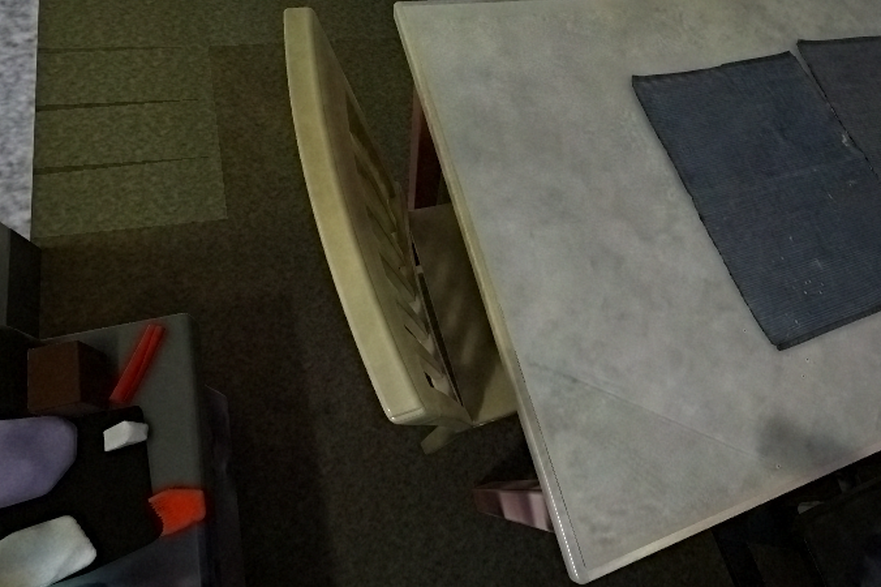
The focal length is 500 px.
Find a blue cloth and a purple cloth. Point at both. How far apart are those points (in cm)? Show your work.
Blue cloth: at (772, 238), depth ≈ 67.3 cm
Purple cloth: at (7, 449), depth ≈ 60.2 cm
Gap across the image ≈ 100.1 cm
Depth gap = 67.3 - 60.2 = 7.1 cm
Straight-line distance = sqrt(gap across the image^2 + depth gap^2) = sqrt(100.1^2 + 7.1^2) = 100.4 cm
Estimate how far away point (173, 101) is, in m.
1.40
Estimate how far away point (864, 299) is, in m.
0.66
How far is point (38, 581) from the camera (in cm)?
58.1
